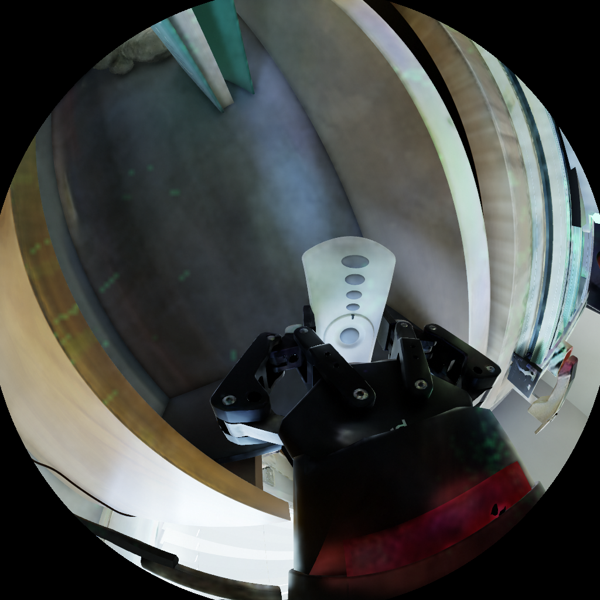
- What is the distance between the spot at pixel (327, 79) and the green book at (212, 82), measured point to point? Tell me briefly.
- 12.5 centimeters
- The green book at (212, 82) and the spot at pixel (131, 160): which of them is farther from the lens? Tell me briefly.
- Probably the spot at pixel (131, 160).
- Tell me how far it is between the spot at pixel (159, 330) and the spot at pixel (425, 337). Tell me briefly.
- Estimated: 34.4 centimeters.
